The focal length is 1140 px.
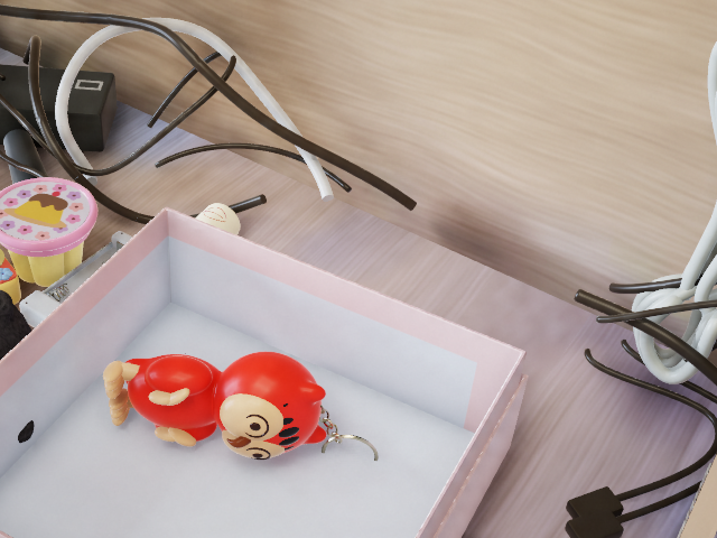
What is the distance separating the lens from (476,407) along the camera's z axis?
0.540 meters

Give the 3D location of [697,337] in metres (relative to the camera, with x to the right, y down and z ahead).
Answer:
(0.161, 0.033, 0.544)

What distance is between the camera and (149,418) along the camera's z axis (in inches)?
20.54

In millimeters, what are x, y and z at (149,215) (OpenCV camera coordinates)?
(-120, -31, 655)

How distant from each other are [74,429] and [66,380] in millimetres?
24

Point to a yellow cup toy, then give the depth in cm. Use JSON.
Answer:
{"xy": [33, 222], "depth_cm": 58.8}

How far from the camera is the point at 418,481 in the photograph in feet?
1.730

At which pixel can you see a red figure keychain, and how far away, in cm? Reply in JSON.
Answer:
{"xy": [263, 401], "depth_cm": 49.9}

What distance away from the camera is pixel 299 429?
0.509m

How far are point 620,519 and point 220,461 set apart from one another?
0.604 ft

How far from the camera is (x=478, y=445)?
0.478 metres

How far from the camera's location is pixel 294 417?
0.504m

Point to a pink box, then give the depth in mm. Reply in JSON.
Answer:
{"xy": [463, 518], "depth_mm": 493}

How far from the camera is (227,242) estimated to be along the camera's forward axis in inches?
21.83

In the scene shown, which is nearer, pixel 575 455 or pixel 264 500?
pixel 264 500

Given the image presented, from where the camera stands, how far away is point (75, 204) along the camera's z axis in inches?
23.67

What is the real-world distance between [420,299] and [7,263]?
0.221 metres

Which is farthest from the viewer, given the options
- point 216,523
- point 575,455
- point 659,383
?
point 659,383

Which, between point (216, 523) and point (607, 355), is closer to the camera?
point (216, 523)

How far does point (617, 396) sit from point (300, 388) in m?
0.177
